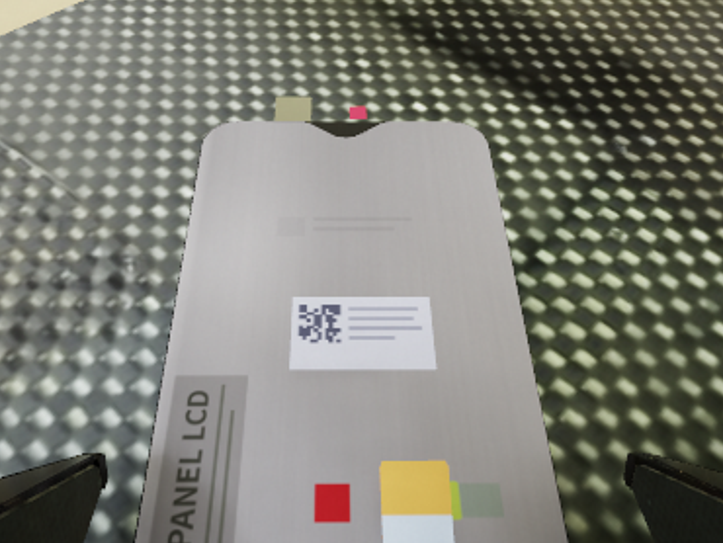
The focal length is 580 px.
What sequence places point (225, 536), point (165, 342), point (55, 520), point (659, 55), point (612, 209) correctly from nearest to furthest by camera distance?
point (55, 520) < point (225, 536) < point (165, 342) < point (612, 209) < point (659, 55)

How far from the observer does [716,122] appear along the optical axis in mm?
155

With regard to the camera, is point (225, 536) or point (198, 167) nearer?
point (225, 536)

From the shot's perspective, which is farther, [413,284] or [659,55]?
[659,55]

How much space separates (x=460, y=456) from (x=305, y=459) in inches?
1.08

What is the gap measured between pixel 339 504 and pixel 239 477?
0.70 inches

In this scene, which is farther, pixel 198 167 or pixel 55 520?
pixel 198 167

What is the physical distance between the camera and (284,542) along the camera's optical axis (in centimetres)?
9.5

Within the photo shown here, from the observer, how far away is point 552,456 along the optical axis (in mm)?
107

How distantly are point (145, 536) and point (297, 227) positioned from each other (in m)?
0.067

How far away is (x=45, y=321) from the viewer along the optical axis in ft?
0.383

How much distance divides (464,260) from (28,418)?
0.092 m

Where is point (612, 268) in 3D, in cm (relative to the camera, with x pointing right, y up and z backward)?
(5.5, 0.1, -12.9)

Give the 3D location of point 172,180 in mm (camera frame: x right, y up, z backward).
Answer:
(-46, 22, -138)

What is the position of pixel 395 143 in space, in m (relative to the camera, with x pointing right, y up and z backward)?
(0.008, 0.032, -0.144)

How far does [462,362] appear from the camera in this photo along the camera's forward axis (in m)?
0.113

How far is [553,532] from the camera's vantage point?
98 mm

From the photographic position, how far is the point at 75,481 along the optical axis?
8.0 centimetres

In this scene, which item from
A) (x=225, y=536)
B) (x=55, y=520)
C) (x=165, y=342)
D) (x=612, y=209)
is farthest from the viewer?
(x=612, y=209)

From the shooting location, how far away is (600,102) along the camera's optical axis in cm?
15.8

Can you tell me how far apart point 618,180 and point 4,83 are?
163 millimetres

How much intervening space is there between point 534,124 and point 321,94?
0.187 feet

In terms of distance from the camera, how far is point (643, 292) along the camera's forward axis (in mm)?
126
